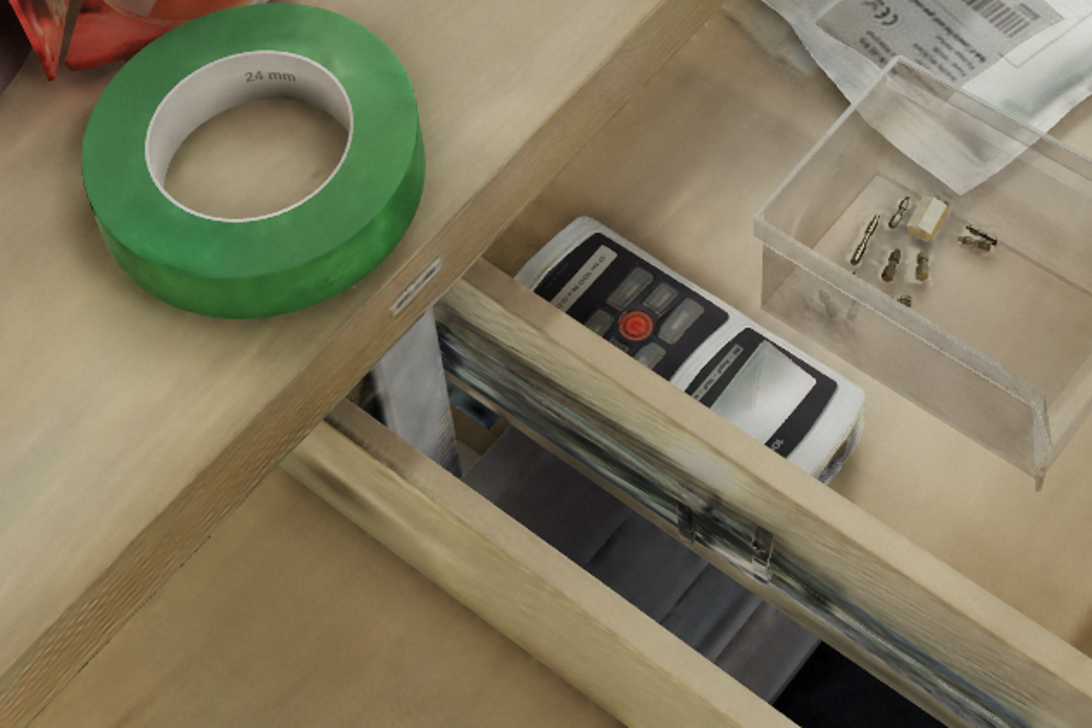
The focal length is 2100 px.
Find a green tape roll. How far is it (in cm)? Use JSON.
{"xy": [275, 266], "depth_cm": 70.1}
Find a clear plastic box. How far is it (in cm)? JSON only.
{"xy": [966, 345], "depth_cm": 77.6}
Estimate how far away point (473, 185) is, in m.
0.746
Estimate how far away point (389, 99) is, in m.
0.738
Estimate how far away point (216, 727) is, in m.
0.796
